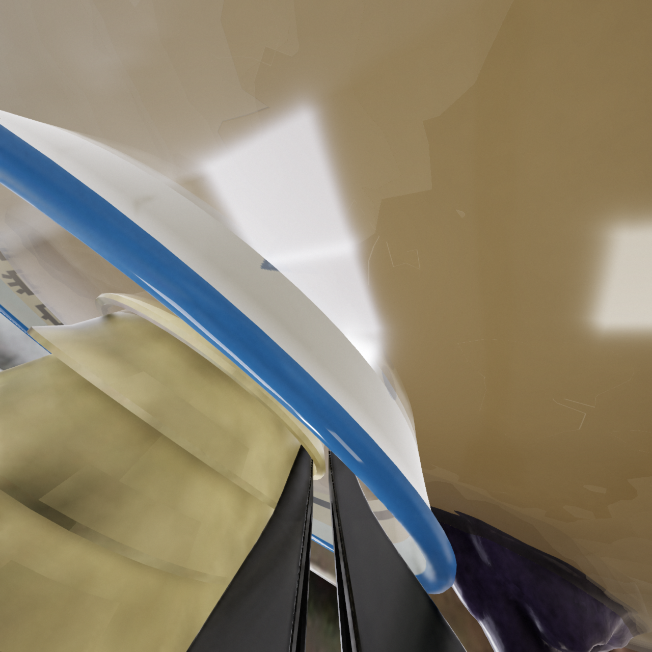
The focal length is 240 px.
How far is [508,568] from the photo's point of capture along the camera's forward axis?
2.93 inches

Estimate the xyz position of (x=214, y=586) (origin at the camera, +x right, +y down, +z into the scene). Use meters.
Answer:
(-0.028, 0.066, 0.062)

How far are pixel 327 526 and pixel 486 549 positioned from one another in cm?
7.6

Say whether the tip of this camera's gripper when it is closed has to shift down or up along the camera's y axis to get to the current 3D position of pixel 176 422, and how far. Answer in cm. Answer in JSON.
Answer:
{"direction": "up", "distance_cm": 2.7}

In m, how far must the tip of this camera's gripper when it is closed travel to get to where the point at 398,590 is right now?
0.055

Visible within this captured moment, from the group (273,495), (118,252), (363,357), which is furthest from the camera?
(273,495)

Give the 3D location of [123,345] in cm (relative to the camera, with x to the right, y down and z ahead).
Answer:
(-5.3, 0.5, 6.4)

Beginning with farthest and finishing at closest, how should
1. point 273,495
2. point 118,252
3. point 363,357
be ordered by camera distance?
point 273,495 > point 363,357 > point 118,252

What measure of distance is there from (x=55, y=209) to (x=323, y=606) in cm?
30.9

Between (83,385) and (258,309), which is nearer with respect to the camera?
(258,309)

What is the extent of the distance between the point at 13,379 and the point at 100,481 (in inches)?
1.55

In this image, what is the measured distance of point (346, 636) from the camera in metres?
0.063

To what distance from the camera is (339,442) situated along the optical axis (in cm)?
2.6

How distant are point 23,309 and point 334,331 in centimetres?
16.2

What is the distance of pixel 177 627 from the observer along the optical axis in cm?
5.2

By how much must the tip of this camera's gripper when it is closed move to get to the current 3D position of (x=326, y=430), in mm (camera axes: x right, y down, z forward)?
(2, -38, -71)

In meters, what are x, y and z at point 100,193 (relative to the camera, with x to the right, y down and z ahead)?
(-0.023, -0.014, 0.025)

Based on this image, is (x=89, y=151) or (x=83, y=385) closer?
(x=89, y=151)

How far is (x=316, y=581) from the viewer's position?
0.220 meters

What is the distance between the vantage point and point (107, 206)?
21 mm

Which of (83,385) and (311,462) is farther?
(311,462)

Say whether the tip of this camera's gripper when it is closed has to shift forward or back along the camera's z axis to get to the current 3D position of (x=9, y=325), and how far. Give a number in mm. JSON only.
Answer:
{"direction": "forward", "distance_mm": 62}

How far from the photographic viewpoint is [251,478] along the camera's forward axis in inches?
2.43

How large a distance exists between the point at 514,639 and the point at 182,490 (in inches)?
4.00

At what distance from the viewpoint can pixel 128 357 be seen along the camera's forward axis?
0.062 meters

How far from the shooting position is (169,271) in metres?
0.021

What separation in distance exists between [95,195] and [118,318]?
70mm
